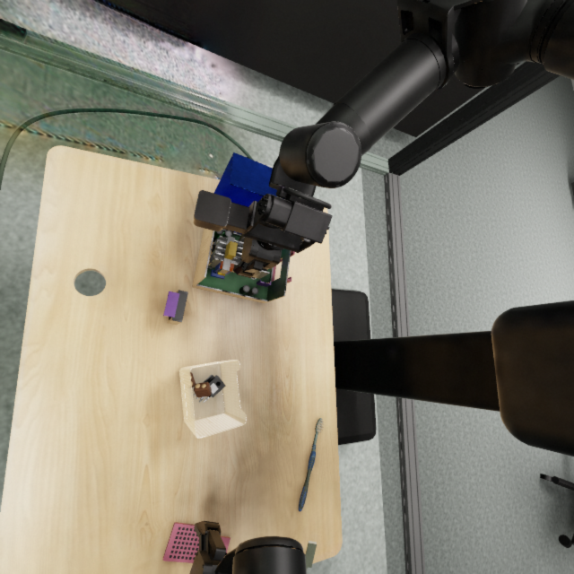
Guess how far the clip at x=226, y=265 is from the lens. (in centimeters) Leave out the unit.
63.0

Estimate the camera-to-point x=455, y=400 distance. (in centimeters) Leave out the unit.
70.4

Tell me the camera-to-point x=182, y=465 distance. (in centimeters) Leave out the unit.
61.8

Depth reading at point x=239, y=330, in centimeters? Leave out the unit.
71.2

